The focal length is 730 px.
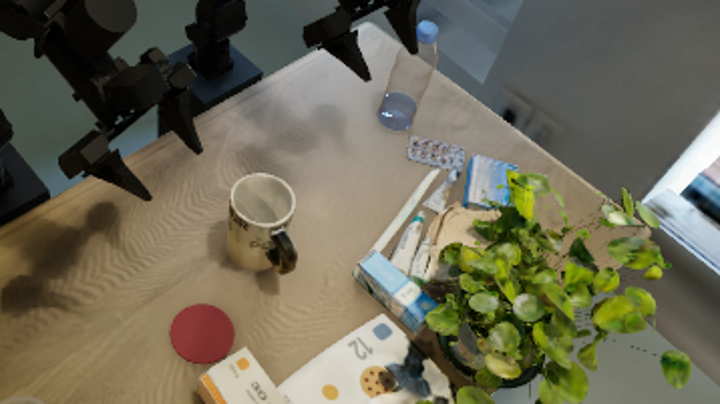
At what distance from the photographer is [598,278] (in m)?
0.922

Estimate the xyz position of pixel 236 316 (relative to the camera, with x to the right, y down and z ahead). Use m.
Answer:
(-0.175, 0.164, 1.045)

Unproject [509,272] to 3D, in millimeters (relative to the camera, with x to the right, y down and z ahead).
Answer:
(173, 82, 931)

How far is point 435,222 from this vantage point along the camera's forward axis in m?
1.221

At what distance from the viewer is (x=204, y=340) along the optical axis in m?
1.008

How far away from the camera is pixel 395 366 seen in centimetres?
105.6

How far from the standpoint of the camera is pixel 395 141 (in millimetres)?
1312

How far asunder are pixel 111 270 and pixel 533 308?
571 millimetres

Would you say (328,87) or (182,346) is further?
(328,87)

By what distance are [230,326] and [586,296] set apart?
454 millimetres

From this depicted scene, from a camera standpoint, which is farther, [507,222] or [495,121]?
[495,121]

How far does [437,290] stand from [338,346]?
18.6cm

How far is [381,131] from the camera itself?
4.328ft

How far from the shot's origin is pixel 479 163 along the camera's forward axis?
1.285 metres

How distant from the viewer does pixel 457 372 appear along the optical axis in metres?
1.076

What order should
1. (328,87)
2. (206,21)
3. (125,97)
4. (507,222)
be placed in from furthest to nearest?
1. (328,87)
2. (206,21)
3. (507,222)
4. (125,97)

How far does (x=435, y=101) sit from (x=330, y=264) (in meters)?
0.421
